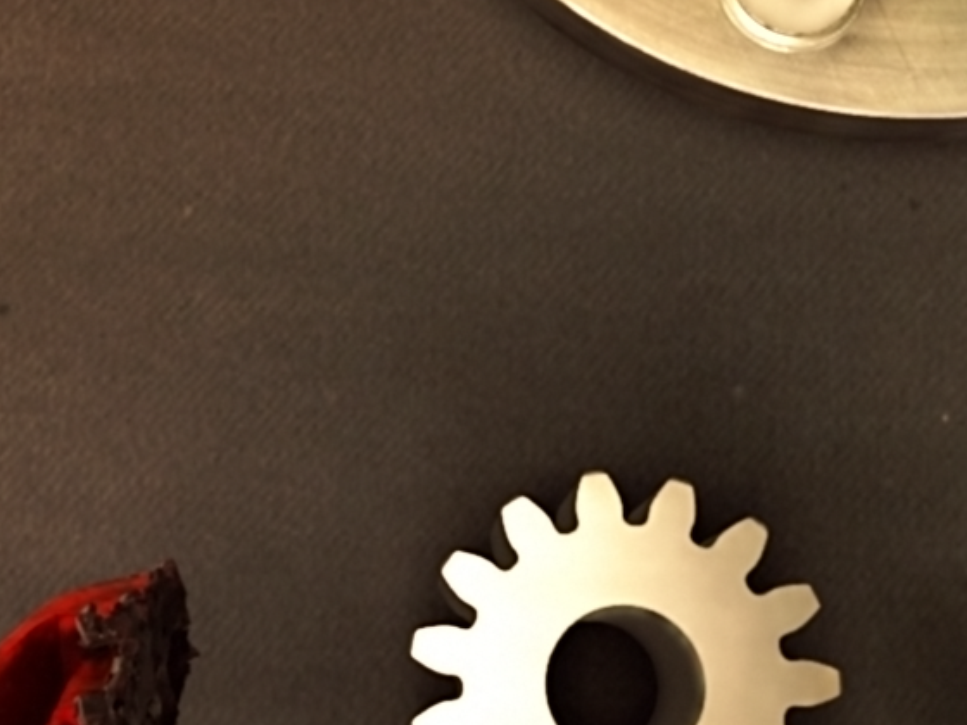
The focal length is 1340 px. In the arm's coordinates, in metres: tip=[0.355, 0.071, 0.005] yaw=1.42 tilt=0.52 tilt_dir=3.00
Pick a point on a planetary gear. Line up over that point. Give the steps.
Planetary gear: at (688, 584)
Going straight down, the gripper lands at: (577, 675)
Offset right in the image ≈ 0.008 m
Offset up in the image ≈ 0.009 m
Image right, in the arm's axes = (cos(yaw), sin(yaw)) = (cos(1.42), sin(1.42)) = (0.150, 0.989)
Image up, in the arm's axes = (-sin(yaw), cos(yaw)) = (-0.989, 0.150)
Move = offset right × image right + offset up × image up = 0.008 × (0.150, 0.989) + 0.009 × (-0.989, 0.150) = (-0.008, 0.009) m
Goal = tip + move = (0.355, 0.071) + (-0.008, 0.009) = (0.347, 0.080) m
Length of the move = √((-0.008)² + 0.009²) = 0.012 m
Lined up before the move (within 0.02 m)? 0.012 < 0.02, so yes
